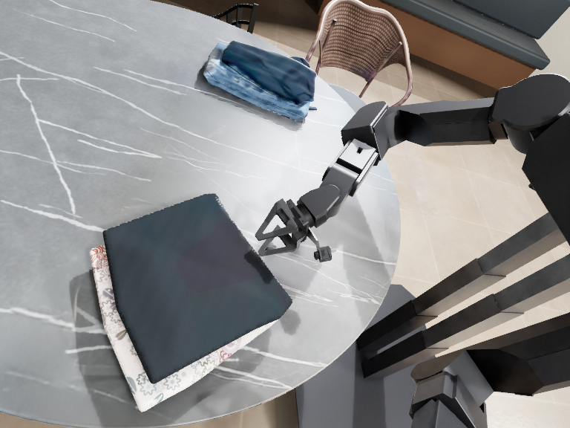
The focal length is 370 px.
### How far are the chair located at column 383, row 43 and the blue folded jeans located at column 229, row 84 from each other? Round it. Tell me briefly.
Around 1.19 metres.

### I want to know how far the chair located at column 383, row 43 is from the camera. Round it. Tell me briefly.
The camera is 1.91 metres from the chair located at column 383, row 43.

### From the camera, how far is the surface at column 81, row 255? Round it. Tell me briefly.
Looks like 0.68 metres.

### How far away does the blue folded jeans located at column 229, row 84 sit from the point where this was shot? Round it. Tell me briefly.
It's roughly 1.07 metres from the lens.

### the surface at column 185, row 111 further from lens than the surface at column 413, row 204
no

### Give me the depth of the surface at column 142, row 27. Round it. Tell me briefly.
Close to 1.15 metres.

